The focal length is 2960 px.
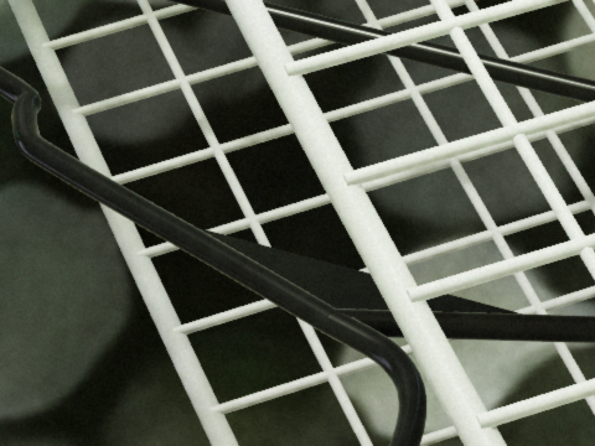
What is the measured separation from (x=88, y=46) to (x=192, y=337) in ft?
0.426

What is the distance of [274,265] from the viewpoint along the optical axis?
2.089 ft

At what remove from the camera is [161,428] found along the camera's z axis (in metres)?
0.900

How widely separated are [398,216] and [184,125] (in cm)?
8.1

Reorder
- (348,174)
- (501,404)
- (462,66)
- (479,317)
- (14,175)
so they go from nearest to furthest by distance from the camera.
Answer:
(348,174), (479,317), (462,66), (501,404), (14,175)

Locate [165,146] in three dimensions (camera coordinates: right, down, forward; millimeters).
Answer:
(-44, -25, 980)

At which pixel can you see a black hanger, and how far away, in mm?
(347, 321), 618 mm

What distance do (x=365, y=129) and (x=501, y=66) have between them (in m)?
0.261

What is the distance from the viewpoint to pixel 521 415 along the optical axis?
0.469 meters

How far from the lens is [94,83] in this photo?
99.0 centimetres

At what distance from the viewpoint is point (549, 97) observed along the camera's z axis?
99.8 cm

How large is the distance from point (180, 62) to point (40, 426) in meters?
0.154

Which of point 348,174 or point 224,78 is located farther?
point 224,78

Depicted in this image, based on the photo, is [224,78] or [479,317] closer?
[479,317]

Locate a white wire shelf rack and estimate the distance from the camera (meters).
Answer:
[46, 67], 0.789 meters

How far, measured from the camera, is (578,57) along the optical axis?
3.295 ft

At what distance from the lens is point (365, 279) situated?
63.7cm

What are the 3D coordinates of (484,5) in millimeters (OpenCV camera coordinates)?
(64, -75, 1021)

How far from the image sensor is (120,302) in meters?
0.937
